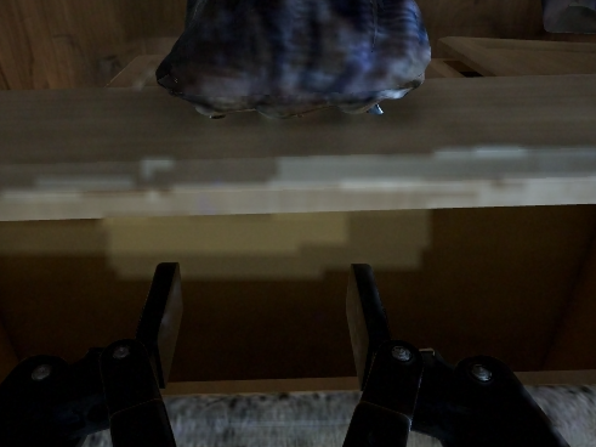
Of point <187, 151> and point <481, 422>, nearest the camera position is point <481, 422>.
The scene depth at the dark towel near <351, 21> is 8in.
The scene depth at point <390, 403> is 4in.
